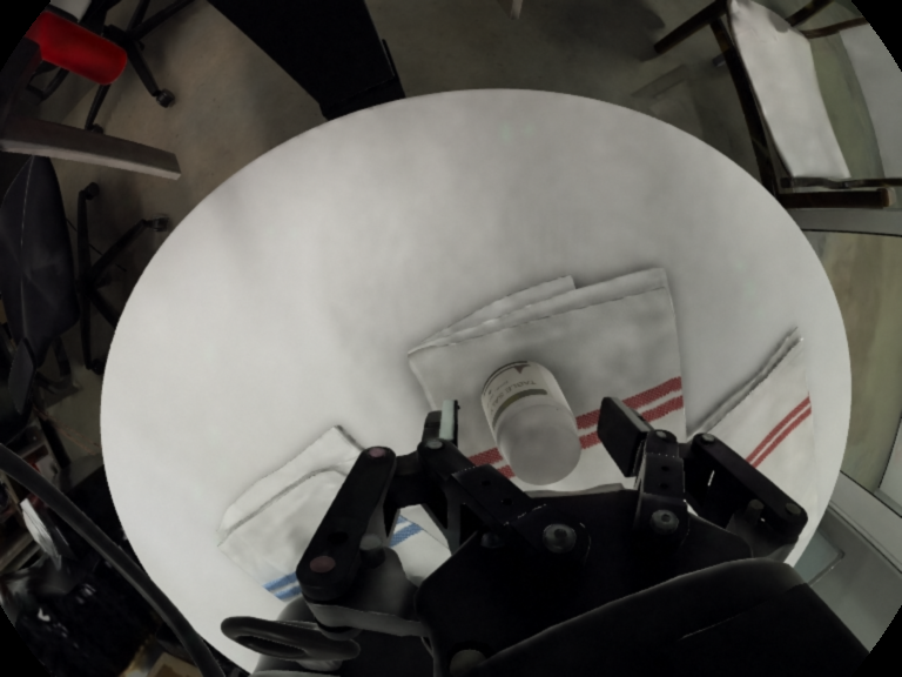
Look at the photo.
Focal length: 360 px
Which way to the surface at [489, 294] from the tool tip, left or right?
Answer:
For the surface at [489, 294], it's left.
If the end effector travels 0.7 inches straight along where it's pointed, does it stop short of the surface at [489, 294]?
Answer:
Yes
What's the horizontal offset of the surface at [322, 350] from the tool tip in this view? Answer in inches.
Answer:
4.4 inches to the left, approximately.
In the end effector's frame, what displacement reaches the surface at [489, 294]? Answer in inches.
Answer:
It's 0.7 inches to the left, 2.0 inches up and 1.6 inches forward in the gripper's frame.
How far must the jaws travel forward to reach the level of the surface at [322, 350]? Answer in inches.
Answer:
1.6 inches more.
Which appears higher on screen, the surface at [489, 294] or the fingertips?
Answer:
In the shot, the surface at [489, 294] appears higher than the fingertips.
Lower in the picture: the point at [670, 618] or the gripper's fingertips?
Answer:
In the picture, the point at [670, 618] appears lower than the gripper's fingertips.
